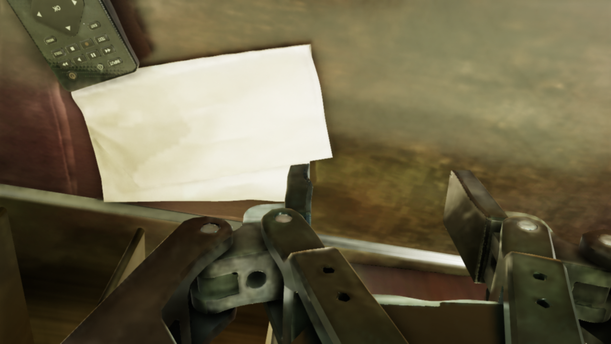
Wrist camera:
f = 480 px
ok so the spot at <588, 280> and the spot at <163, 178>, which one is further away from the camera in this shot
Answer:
the spot at <163, 178>
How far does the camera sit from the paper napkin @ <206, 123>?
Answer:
approx. 34.7 centimeters
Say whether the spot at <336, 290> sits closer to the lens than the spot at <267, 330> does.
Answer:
yes
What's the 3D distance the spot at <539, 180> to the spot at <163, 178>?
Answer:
approx. 28.7 centimeters
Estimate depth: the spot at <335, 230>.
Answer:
approx. 40.0 centimeters
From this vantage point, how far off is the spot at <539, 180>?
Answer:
approx. 36.7 centimeters
